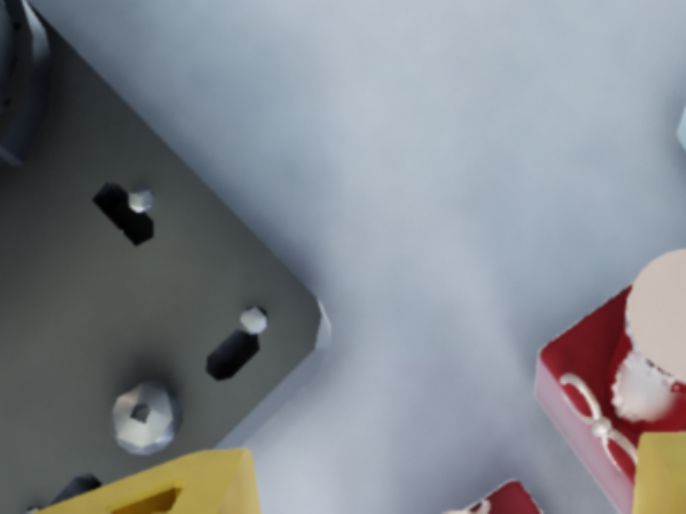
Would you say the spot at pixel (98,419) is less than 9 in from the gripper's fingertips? yes
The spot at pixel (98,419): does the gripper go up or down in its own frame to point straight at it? down
